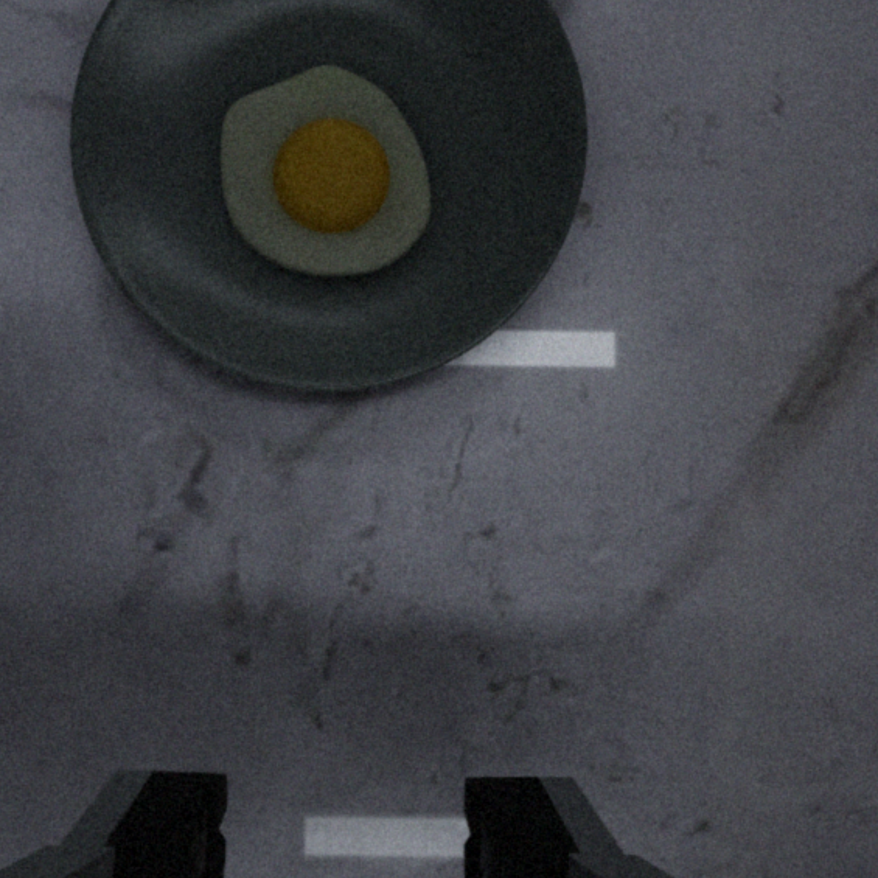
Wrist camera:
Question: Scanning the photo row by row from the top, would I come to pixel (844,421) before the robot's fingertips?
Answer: Yes.

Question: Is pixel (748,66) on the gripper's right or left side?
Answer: Right.

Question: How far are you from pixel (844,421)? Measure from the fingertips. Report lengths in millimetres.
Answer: 235 mm.

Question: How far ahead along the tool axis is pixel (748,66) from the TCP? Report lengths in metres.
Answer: 0.121 m.

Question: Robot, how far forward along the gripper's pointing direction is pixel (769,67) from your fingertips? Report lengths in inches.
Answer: 4.7 in.

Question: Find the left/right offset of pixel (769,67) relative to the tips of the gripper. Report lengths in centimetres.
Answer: Right by 16.1 cm.

